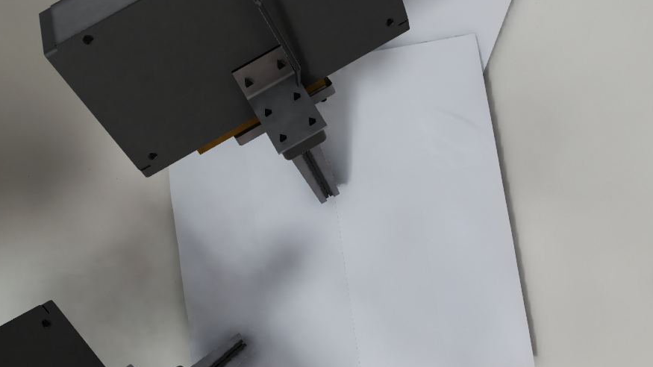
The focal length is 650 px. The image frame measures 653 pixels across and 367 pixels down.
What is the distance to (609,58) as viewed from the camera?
42.6 cm

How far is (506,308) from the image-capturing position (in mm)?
399

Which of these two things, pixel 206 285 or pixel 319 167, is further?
pixel 206 285

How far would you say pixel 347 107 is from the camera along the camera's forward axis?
422mm

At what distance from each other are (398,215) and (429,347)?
0.08m

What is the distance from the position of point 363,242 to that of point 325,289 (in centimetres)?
3.8

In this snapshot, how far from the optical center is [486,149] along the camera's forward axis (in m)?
0.41

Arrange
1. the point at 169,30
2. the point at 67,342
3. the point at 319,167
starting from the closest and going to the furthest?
the point at 169,30 → the point at 67,342 → the point at 319,167

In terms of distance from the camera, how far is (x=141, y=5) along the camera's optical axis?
0.28 m

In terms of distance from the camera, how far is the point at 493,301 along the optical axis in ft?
1.31

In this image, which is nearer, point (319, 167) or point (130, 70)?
point (130, 70)

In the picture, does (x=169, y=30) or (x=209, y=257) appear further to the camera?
(x=209, y=257)

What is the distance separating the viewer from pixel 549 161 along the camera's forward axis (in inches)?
16.50

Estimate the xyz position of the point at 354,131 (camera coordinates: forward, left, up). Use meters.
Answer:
(0.420, -0.018, 0.033)

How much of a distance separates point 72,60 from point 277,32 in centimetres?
9.0

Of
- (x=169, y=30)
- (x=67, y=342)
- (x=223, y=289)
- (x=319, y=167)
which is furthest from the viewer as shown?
(x=223, y=289)

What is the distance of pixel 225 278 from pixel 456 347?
0.489 ft

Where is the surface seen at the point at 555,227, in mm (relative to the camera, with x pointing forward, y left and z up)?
(414, -145, -28)

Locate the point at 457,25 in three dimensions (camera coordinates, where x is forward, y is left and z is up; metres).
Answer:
(0.422, -0.085, 0.102)

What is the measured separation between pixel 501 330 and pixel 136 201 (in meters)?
0.24

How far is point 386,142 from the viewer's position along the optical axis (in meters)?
0.42

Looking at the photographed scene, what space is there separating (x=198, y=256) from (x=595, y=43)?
29.3 cm

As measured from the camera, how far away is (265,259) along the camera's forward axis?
414 mm
